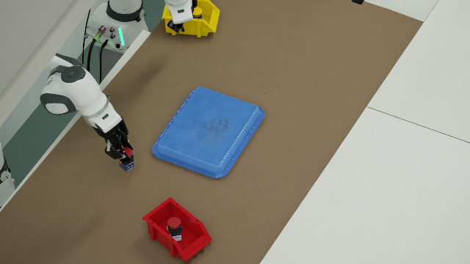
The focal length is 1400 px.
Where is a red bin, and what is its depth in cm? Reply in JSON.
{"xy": [158, 229], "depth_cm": 410.2}
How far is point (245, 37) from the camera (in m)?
4.748
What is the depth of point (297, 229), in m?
4.183
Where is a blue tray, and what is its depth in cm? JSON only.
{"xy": [215, 146], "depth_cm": 437.2}
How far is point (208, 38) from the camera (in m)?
4.750
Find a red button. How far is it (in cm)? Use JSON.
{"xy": [171, 225], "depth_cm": 411.6}
